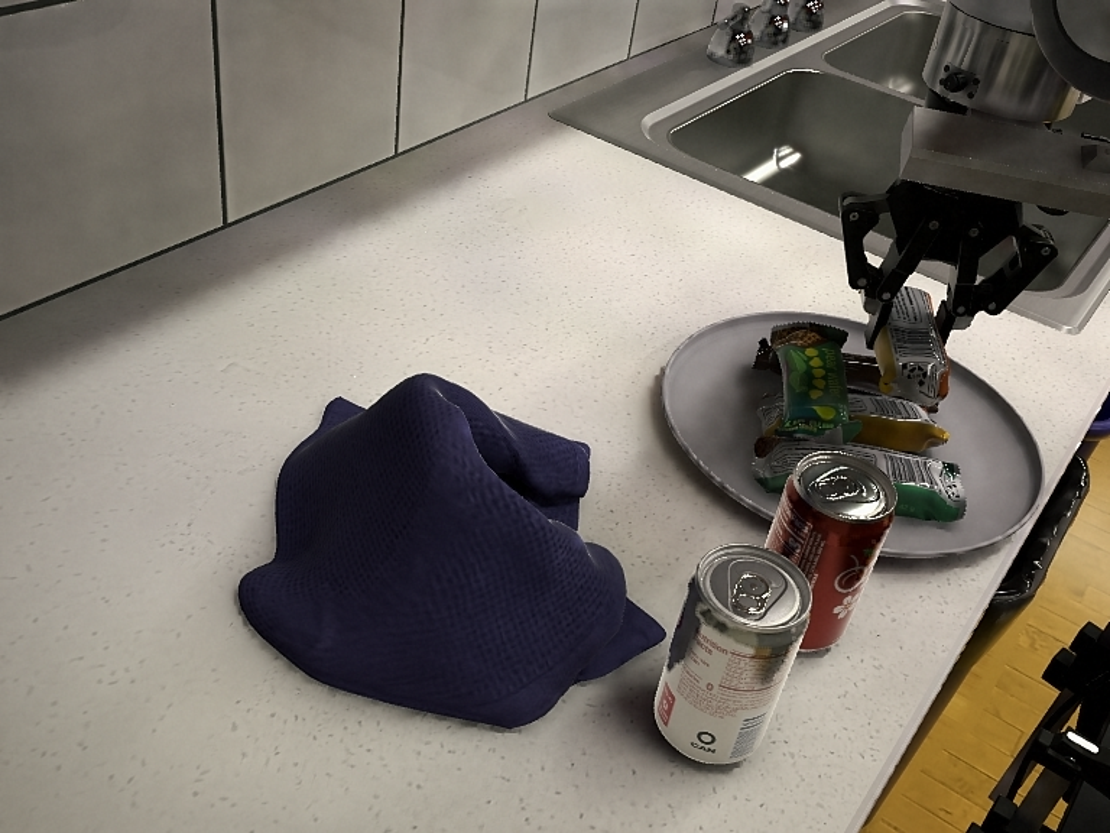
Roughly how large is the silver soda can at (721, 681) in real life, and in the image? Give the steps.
Real span ≈ 11.0 cm
Endpoints: (696, 760), (766, 548)
Apparent span = √((766 − 696)² + (760 − 548)²) = 223 px
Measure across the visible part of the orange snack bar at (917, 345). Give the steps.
Real span ≈ 4.5 cm
Endpoints: (874, 351), (943, 342)
Apparent span = √((943 − 874)² + (351 − 342)²) = 70 px
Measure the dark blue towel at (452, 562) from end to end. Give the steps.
Real span ≈ 23.6 cm
Endpoints: (277, 481), (644, 651)
Apparent span = √((644 − 277)² + (651 − 481)²) = 404 px
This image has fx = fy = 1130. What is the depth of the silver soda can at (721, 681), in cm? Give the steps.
Distance = focal length × real span ÷ apparent span = 1130 × 11.0 ÷ 223 = 55.7 cm
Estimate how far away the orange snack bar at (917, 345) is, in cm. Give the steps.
Distance = focal length × real span ÷ apparent span = 1130 × 4.5 ÷ 70 = 72.6 cm
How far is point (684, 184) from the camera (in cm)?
108.1
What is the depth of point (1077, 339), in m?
0.947
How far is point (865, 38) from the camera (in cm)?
154.7
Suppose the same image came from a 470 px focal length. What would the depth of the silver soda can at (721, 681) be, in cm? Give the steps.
Distance = focal length × real span ÷ apparent span = 470 × 11.0 ÷ 223 = 23.2 cm
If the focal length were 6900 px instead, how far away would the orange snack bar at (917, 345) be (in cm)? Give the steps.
Distance = focal length × real span ÷ apparent span = 6900 × 4.5 ÷ 70 = 443.6 cm
